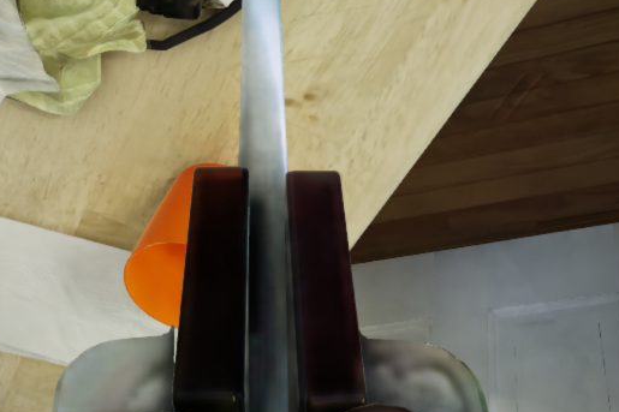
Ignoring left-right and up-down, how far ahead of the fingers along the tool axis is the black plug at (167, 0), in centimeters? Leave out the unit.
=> 36.4
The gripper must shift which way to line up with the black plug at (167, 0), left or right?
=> left
